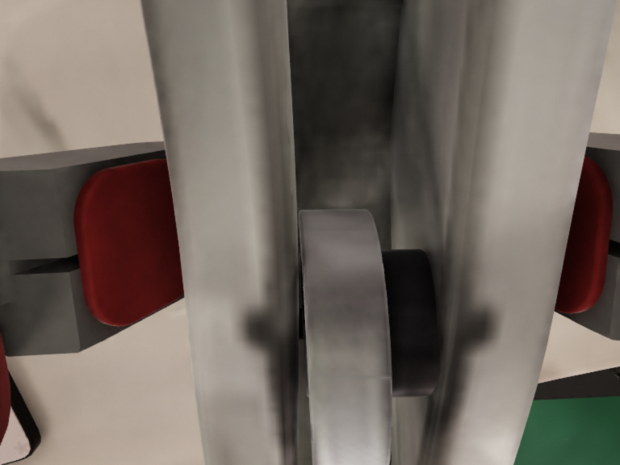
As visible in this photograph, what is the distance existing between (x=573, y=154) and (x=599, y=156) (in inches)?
1.26

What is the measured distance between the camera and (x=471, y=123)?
0.236 feet

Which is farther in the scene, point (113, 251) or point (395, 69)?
point (395, 69)

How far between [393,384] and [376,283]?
2.1cm

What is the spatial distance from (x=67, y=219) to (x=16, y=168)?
12 millimetres

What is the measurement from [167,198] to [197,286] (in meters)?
0.04

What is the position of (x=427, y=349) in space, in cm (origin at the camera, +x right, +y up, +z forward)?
(1.9, -1.9, 8.9)

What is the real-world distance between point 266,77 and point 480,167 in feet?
0.10

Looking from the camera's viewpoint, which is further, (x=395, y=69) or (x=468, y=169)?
(x=395, y=69)

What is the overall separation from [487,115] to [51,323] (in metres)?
0.08

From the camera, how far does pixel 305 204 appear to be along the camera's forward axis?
14.9 centimetres

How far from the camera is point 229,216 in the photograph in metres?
0.08

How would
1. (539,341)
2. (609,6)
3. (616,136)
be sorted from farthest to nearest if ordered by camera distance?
(616,136), (539,341), (609,6)

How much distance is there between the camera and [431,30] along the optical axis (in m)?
0.09

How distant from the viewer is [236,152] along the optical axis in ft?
0.24

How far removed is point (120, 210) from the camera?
10.5 centimetres

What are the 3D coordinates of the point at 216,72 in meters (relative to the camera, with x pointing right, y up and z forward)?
(-0.011, 0.020, 0.069)

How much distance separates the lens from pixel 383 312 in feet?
0.26

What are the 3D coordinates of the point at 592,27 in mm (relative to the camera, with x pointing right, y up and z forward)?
(33, 24, 65)

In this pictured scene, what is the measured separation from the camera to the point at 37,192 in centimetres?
9.5

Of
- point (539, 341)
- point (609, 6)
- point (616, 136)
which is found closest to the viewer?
point (609, 6)

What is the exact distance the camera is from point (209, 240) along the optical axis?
8.0 centimetres
